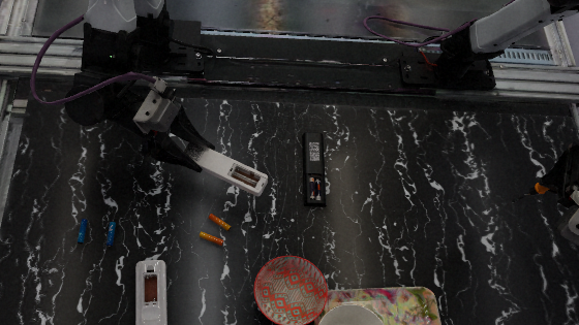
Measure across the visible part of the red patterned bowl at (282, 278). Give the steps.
Physical size ≈ 11.7 cm
Edge pixels: (254, 291), (327, 291)
Size in pixels = 327 − 254 = 73 px
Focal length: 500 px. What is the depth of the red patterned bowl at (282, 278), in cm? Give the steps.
Depth = focal length × physical size / size in pixels = 500 × 11.7 / 73 = 80.1 cm
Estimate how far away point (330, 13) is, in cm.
110.4
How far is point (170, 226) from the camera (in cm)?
88.1
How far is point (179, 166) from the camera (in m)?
0.929
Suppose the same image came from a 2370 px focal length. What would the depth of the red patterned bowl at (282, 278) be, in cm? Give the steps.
Depth = focal length × physical size / size in pixels = 2370 × 11.7 / 73 = 379.8 cm
